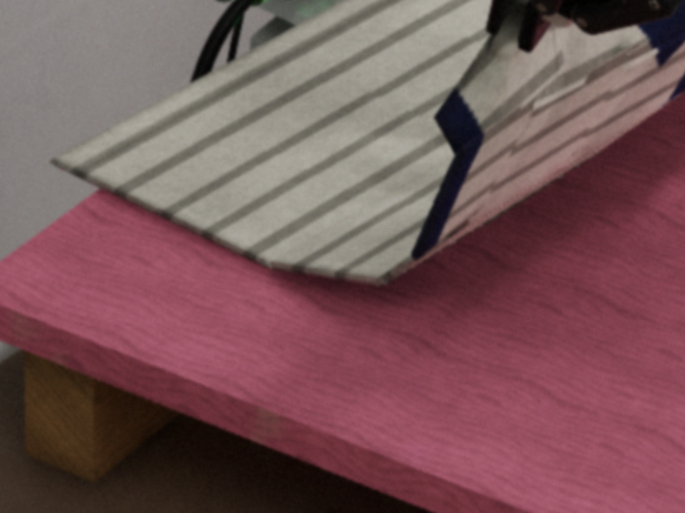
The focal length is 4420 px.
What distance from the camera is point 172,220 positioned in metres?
2.084

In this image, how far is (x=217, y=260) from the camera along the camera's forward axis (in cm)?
206.1

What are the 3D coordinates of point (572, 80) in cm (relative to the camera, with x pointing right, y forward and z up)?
(9.9, 191.2, 7.6)

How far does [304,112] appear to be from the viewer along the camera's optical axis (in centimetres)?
216.9

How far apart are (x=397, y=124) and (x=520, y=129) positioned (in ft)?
0.868

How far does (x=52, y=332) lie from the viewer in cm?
201.3

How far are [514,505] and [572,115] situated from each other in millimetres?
178

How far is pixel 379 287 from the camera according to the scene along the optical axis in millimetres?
2046

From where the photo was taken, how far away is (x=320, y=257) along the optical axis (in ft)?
6.713

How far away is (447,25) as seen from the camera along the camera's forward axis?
7.368ft

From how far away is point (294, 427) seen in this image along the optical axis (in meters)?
1.954

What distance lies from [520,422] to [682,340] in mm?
103

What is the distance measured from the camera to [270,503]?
206.4cm

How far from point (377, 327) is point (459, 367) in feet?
0.158

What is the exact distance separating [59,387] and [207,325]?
8.7 centimetres

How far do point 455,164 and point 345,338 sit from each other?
0.583ft

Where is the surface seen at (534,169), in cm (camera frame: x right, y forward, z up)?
(8.5, 196.6, 3.9)

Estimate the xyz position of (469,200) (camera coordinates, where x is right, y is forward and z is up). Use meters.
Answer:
(0.055, 1.912, 0.024)
